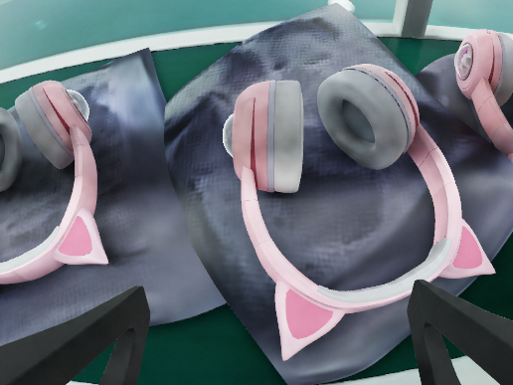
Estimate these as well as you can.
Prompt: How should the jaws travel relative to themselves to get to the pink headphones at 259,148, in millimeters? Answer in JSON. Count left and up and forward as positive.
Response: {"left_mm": 11, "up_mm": 5, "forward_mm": 147}

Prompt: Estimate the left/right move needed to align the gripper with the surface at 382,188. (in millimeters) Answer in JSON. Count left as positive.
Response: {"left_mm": -94}

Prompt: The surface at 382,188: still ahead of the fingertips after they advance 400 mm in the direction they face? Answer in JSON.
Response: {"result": false}

